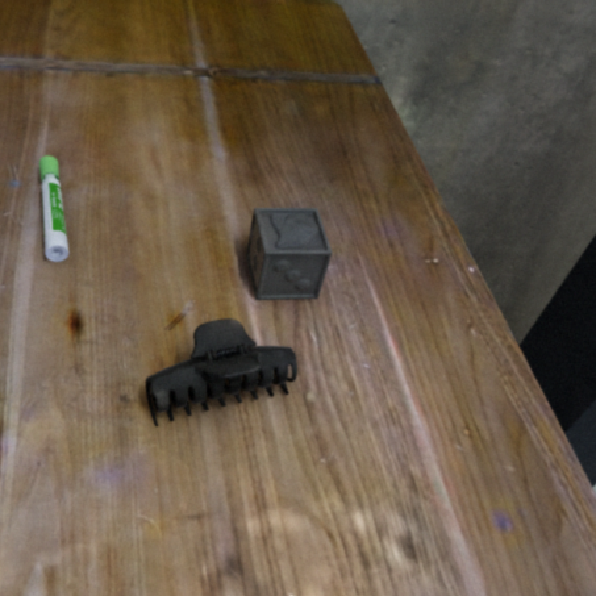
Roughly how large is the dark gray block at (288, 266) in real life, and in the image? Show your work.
Real size ≈ 7.4 cm
Edge pixels: (288, 207), (288, 299)
Apparent size = 299 - 207 = 92 px
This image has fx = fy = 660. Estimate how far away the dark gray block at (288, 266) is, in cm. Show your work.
Depth = focal length · real size / apparent size = 660 · 7.4 / 92 = 53.1 cm
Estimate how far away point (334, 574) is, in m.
0.397
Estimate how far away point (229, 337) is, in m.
0.446
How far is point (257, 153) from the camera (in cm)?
67.6
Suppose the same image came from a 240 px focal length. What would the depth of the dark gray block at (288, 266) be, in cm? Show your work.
Depth = focal length · real size / apparent size = 240 · 7.4 / 92 = 19.3 cm
